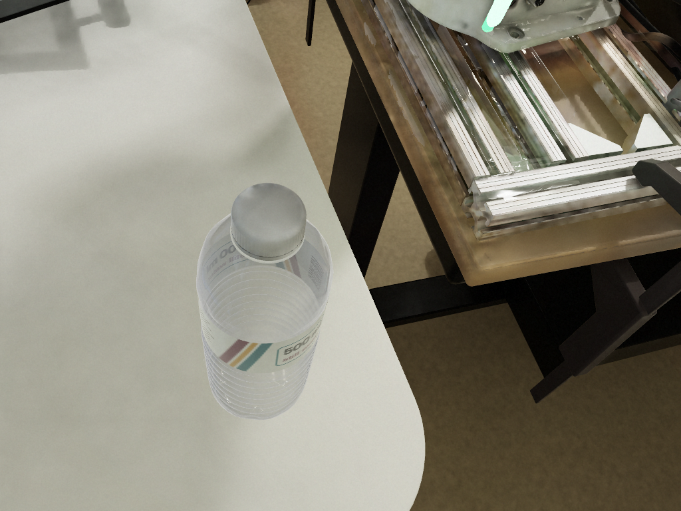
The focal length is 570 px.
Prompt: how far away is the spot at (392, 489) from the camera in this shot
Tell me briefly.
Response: 36.0 centimeters or so.

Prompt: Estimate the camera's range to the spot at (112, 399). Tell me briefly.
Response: About 36.4 centimeters.

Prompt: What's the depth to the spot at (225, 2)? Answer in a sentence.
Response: That's 58.6 centimeters.

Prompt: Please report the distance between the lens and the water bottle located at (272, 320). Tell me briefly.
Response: Approximately 24.0 centimeters.

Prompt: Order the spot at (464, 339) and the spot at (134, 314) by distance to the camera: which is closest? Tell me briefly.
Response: Closer: the spot at (134, 314)

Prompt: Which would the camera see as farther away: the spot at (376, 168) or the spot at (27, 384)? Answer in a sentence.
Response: The spot at (376, 168), it's more distant.

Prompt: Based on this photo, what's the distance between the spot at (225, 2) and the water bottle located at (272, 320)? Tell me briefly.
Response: Close to 46.0 centimeters.

